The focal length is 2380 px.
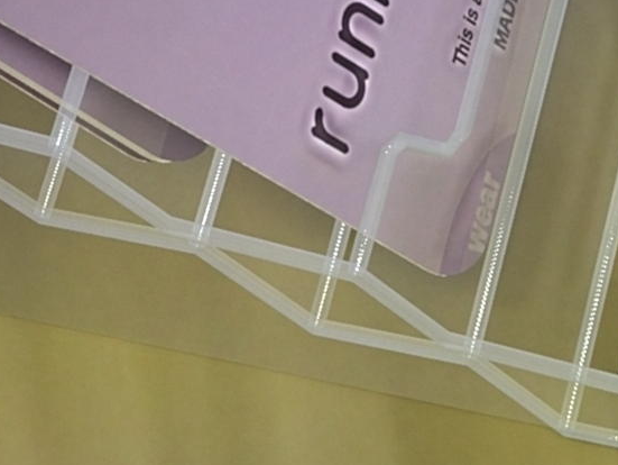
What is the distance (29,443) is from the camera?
0.28 m

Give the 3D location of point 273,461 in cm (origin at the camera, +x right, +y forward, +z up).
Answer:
(-0.4, 27.6, -2.6)

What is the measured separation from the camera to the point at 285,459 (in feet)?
0.91

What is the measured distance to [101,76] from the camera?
0.22 meters

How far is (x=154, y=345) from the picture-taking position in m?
0.28

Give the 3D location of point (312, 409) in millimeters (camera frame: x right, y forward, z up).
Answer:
(0, 278, -21)

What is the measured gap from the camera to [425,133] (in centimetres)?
25.2

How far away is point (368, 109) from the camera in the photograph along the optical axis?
9.72 inches

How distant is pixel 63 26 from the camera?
220 mm

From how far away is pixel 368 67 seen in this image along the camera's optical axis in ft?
0.81

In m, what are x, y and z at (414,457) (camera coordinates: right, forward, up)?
(0.012, 0.273, -0.026)

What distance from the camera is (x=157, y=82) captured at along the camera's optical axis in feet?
0.75
